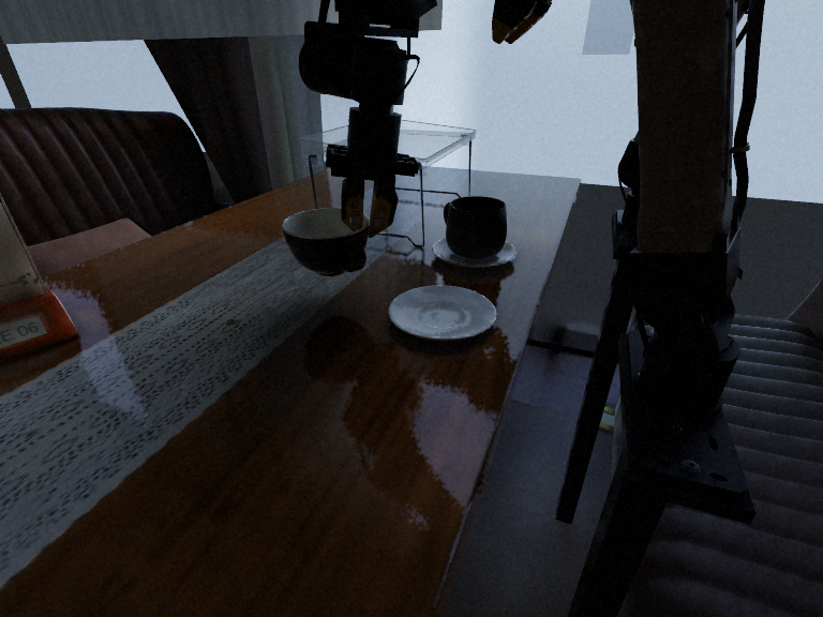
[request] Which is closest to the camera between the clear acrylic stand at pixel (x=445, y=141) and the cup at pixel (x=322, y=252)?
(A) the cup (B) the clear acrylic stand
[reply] A
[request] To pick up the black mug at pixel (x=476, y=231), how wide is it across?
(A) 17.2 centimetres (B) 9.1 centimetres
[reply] B
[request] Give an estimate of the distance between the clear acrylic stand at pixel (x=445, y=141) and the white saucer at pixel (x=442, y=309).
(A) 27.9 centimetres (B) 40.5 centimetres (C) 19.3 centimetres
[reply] B
